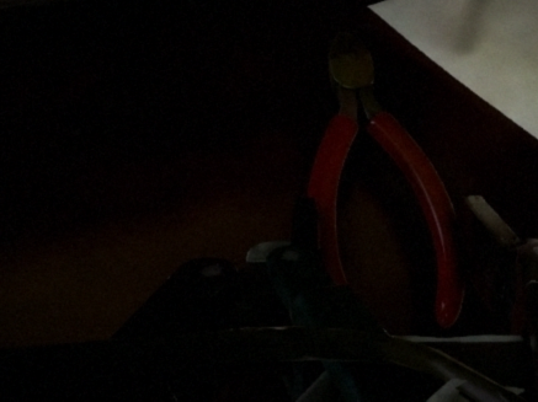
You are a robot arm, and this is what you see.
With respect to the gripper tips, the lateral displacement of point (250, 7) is 5.2 cm to the left.
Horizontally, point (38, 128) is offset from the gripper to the left.
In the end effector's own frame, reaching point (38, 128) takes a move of 13.8 cm to the left, 1.9 cm up and 5.6 cm forward.
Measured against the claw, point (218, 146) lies left.
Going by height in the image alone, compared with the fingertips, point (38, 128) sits higher.
